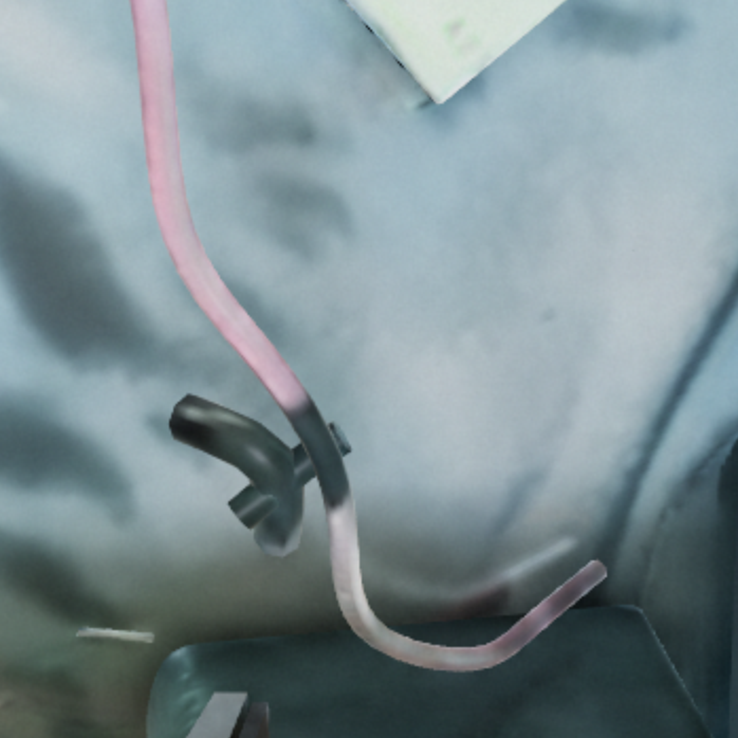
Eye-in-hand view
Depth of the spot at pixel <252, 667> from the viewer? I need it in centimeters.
24.8
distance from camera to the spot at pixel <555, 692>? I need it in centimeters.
24.4
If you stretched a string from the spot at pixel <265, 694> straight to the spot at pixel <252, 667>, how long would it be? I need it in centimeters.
0.8
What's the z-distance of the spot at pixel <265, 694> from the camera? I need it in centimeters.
24.1
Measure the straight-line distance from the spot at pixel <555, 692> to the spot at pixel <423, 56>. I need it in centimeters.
9.7
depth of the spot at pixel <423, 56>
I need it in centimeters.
22.5
